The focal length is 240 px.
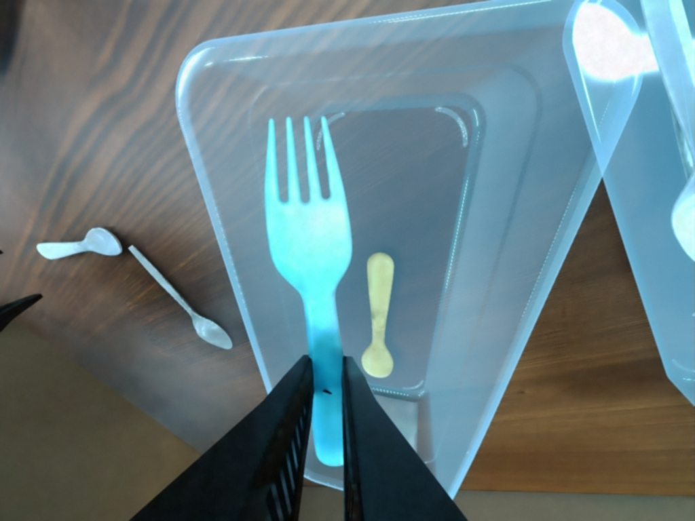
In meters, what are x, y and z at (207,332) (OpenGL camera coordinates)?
(-0.174, -0.090, -0.299)

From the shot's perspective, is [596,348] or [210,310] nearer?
[596,348]

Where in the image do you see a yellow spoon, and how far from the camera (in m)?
(376, 272), 0.201 m

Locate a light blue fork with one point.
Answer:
(320,260)

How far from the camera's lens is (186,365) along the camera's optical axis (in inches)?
14.99

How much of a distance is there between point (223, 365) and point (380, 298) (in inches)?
11.05

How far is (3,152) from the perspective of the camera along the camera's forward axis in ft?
0.812

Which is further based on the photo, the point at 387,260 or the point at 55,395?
the point at 55,395

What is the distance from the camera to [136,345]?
1.271 feet

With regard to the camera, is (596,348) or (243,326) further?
(243,326)

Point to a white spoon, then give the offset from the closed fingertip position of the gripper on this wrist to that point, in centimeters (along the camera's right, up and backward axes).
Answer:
[207,334], offset (-16.6, -4.6, -19.4)

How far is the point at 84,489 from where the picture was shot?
428 mm

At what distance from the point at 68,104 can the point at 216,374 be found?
1.157ft

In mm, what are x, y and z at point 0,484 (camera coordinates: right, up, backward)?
(-534, -345, -370)

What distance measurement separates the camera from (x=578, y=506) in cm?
30.1

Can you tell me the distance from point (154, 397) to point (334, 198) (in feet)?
2.057

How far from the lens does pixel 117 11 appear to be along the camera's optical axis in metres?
0.161

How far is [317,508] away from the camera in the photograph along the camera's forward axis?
0.477 meters

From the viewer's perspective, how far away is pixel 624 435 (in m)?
0.242

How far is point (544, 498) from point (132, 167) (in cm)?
61.9
